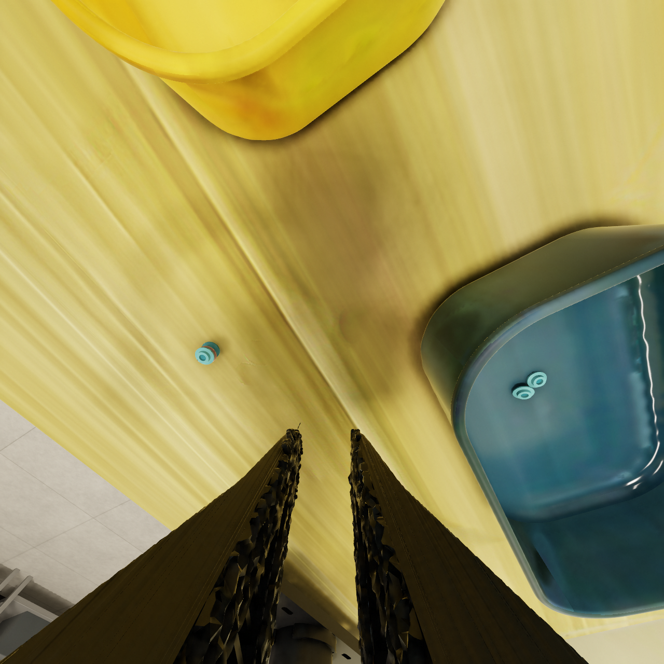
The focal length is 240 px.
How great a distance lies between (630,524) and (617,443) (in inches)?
2.23

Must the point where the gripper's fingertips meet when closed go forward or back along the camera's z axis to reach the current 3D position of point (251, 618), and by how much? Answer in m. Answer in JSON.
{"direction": "back", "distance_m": 0.035}

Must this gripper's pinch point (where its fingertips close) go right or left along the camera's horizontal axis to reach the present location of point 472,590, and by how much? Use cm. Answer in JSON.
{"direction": "right", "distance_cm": 2.2}

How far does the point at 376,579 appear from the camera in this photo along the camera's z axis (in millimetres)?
44

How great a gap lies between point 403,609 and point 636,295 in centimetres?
19.7

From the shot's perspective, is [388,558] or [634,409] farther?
[634,409]

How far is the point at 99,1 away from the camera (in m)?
0.071

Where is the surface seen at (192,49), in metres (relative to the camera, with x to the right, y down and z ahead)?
(-0.059, -0.120, 0.101)

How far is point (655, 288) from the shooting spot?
5.00 inches

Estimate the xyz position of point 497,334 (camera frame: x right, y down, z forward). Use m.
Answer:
(0.057, 0.001, 0.083)

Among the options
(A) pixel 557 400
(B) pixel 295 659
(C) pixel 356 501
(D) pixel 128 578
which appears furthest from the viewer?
(B) pixel 295 659

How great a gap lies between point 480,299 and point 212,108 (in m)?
0.130

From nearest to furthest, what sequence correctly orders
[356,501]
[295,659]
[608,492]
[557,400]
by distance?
[356,501] < [557,400] < [608,492] < [295,659]

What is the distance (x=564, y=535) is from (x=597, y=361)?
139 mm

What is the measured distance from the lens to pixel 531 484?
18.8 cm

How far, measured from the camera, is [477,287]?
121 mm

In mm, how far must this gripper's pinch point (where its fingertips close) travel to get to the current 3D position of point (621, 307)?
181

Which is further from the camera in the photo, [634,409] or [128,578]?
[634,409]

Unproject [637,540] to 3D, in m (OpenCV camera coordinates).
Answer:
(0.207, 0.141, 0.162)

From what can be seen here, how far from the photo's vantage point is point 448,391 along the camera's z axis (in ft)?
0.350

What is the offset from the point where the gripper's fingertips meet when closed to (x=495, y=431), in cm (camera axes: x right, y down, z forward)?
(11.8, 2.8, 7.8)

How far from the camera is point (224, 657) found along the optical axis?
33mm

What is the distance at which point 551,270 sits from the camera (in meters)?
0.100

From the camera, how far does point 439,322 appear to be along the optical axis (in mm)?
127

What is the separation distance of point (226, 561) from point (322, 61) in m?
0.127

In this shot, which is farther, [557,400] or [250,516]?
[557,400]
